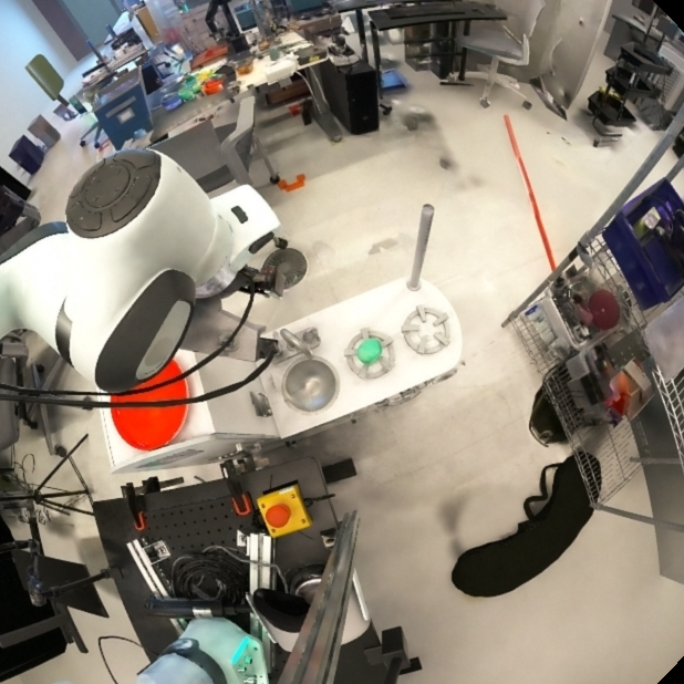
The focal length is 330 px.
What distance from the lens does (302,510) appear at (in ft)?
1.644

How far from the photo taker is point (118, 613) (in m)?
1.068

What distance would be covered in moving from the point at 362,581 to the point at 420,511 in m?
0.378

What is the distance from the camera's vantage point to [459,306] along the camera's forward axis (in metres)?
1.367

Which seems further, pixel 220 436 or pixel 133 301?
pixel 220 436

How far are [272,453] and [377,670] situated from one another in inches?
37.08

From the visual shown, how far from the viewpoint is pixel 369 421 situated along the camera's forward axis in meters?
1.276

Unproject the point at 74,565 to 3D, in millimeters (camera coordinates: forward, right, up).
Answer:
(616, -822, -706)

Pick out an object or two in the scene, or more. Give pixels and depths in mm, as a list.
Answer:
- yellow box (292, 504): 505 mm

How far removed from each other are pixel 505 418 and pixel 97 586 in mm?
2283

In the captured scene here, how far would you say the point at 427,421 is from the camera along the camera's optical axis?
49.29 inches

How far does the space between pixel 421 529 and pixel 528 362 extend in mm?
820

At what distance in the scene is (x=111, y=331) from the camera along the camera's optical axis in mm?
177

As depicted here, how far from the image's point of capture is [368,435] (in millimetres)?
1260

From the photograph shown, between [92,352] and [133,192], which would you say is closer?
[133,192]

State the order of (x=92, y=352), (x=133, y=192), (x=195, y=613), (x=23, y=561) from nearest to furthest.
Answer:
(x=133, y=192), (x=92, y=352), (x=195, y=613), (x=23, y=561)

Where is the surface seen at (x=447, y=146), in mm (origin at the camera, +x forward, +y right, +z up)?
(1633, 633, 1135)

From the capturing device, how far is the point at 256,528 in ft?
1.761
